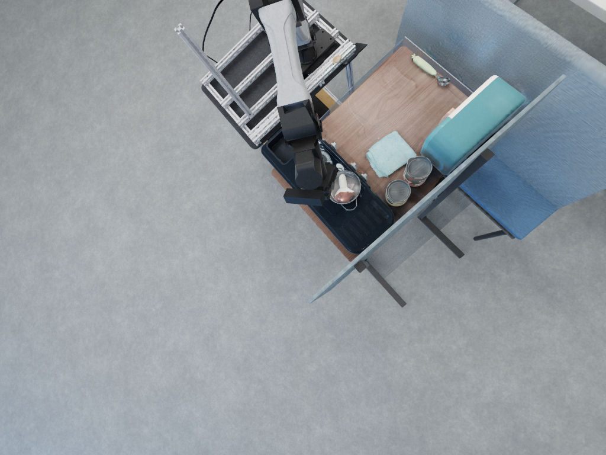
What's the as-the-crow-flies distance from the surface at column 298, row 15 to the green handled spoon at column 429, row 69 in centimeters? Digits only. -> 48.4
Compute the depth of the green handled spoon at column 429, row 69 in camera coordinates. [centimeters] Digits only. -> 88.1
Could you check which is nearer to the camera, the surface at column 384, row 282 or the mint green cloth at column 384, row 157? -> mint green cloth at column 384, row 157
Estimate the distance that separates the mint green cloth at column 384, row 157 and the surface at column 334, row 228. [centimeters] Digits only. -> 26.8
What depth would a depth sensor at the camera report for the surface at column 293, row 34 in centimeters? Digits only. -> 56.6
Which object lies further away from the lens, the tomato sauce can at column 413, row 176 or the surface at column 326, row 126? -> surface at column 326, row 126
